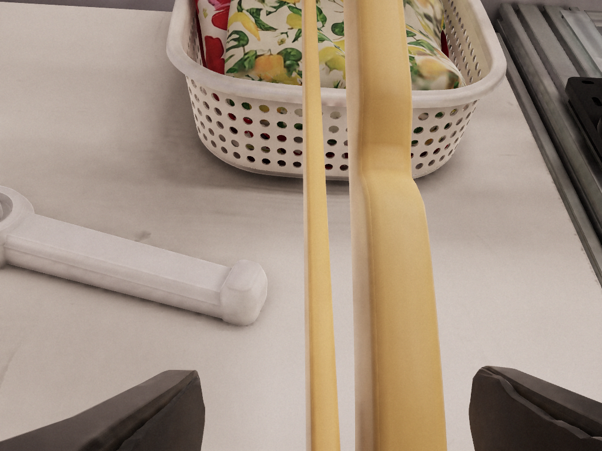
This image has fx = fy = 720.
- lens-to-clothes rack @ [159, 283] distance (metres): 0.416
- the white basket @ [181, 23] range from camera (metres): 0.523
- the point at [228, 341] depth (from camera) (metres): 0.406
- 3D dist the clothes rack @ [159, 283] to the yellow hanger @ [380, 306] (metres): 0.375
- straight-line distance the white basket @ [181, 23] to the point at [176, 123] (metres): 0.088
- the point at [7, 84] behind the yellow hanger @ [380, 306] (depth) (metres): 0.559
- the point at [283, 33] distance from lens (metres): 0.518
